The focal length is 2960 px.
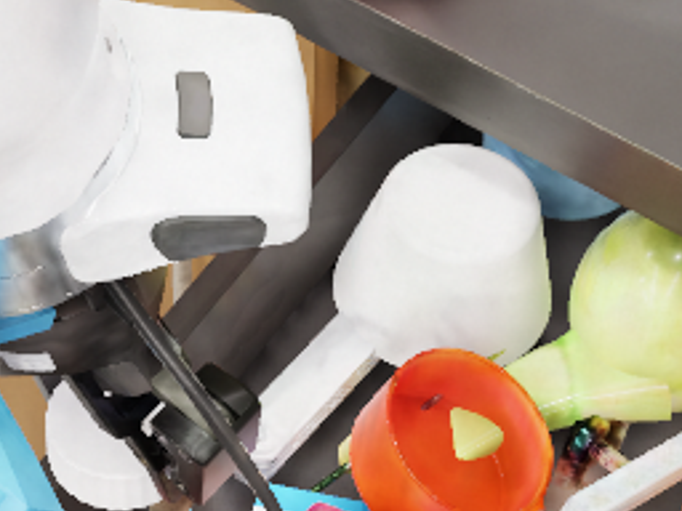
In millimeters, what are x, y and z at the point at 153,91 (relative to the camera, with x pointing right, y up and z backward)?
(-51, 45, -805)

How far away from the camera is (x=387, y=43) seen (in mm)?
1150

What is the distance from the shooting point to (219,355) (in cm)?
117.3

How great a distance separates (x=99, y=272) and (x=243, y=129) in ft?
0.18

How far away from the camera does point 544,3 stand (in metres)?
1.14

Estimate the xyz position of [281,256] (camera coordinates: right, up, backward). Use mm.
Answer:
(-24, -1, -1180)

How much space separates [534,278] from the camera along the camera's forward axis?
118.2 cm

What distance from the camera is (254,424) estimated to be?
0.90m

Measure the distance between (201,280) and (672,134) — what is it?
0.19 meters

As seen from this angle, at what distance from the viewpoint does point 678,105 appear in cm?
111.5

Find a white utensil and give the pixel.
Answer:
(574,507)

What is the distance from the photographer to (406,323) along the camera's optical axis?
117.5 cm

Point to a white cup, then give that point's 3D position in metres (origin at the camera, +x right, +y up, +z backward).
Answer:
(464, 219), at (0.049, 0.014, -1.166)

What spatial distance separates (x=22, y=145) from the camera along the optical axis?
29.41 inches

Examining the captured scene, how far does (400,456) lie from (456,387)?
2.68 inches
